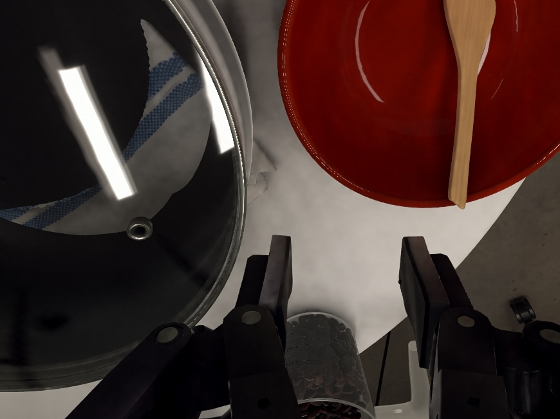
pre-approach end effector alignment for the spot at pixel (366, 22): Right 1.8 centimetres, up 5.7 centimetres.
vertical error from the tool axis to the spot at pixel (8, 417), wrist view: Down 27.4 centimetres.
the spot at pixel (46, 391) forward offset from the gripper tips along the gripper's axis: 16.3 centimetres.
alignment offset from the gripper's centerline to the spot at pixel (46, 391): Left 23.9 centimetres, down 24.1 centimetres.
measured depth of the spot at pixel (366, 22): 26.9 centimetres.
the spot at pixel (8, 417) along-axis offset from the fingertips: 16.4 centimetres.
